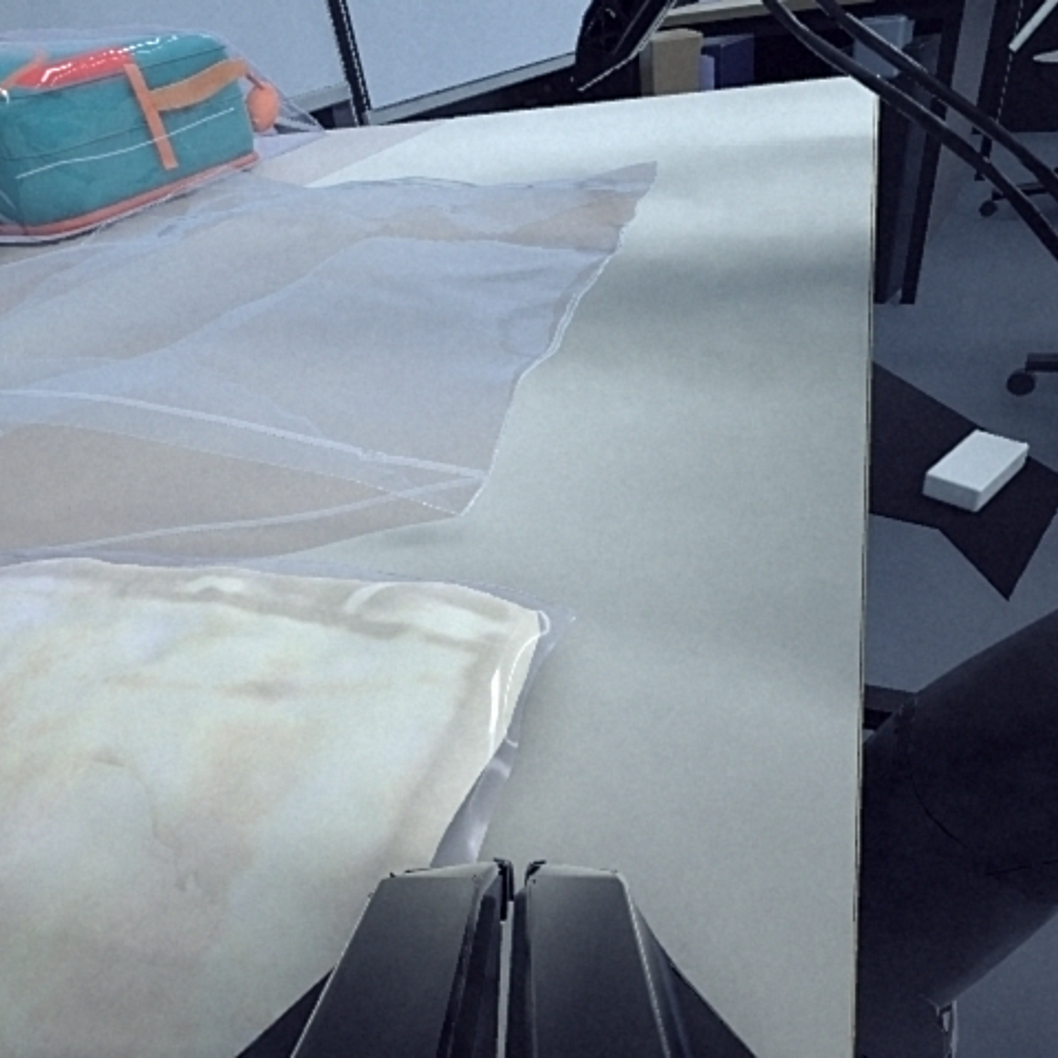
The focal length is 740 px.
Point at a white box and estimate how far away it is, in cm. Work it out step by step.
Pixel: (973, 483)
Endpoints: (954, 448), (997, 491)
Size in pixels = sqrt((997 - 954)^2 + (491 - 448)^2) = 61 px
Physical size ≈ 11.3 cm
Distance from the camera = focal length * physical size / size in pixels = 740 * 11.3 / 61 = 137.1 cm
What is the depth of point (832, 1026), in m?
0.082
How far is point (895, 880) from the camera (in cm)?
37.6
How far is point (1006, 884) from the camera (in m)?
0.342
